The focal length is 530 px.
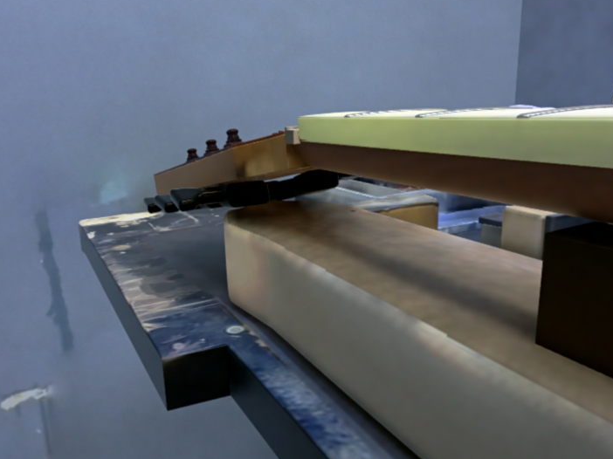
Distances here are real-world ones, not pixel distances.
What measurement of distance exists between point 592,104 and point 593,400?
0.86 meters

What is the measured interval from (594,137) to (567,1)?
901 millimetres

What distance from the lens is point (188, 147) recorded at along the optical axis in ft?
2.31

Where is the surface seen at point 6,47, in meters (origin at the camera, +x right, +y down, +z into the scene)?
(-0.332, -0.201, 0.588)

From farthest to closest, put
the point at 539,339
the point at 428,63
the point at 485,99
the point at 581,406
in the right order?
the point at 485,99, the point at 428,63, the point at 539,339, the point at 581,406

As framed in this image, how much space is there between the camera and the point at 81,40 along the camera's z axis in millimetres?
620

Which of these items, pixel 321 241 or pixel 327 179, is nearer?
pixel 321 241

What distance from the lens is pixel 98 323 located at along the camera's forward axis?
0.70m

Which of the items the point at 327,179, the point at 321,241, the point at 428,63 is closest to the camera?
the point at 321,241

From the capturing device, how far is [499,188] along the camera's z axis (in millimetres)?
121

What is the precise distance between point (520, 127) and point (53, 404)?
0.74m

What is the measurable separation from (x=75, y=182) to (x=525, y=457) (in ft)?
2.10

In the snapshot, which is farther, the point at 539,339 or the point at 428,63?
the point at 428,63

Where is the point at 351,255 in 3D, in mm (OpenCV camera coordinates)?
(16, 9, 188)

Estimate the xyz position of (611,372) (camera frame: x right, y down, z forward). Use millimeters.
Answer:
(60, 28, 105)

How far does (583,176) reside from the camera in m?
0.10

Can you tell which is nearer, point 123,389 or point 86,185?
point 86,185

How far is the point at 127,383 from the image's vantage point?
0.73m

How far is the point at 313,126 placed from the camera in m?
0.18

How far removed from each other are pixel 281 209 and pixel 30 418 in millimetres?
598

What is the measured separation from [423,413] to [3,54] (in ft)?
2.06

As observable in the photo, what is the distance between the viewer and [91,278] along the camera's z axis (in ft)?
2.24

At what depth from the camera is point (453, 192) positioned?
143mm
